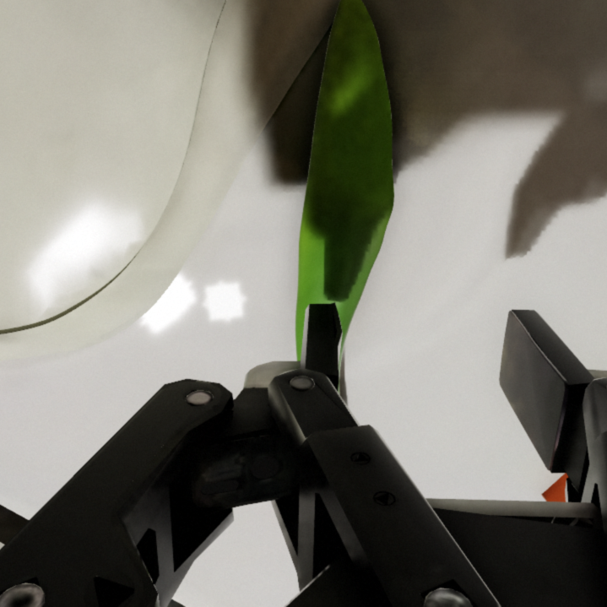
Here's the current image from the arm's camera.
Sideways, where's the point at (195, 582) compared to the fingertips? left 70 millimeters
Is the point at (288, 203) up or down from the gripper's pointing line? up
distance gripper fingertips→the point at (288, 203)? 54 millimeters
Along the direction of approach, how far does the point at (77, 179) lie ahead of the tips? 22 millimeters
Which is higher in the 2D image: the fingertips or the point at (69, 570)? the fingertips
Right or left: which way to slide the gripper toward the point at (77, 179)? left
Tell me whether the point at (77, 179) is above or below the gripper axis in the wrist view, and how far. up 36 millimeters
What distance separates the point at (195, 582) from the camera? 251 millimeters
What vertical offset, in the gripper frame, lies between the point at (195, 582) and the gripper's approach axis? down 120 millimeters
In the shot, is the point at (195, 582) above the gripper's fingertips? no
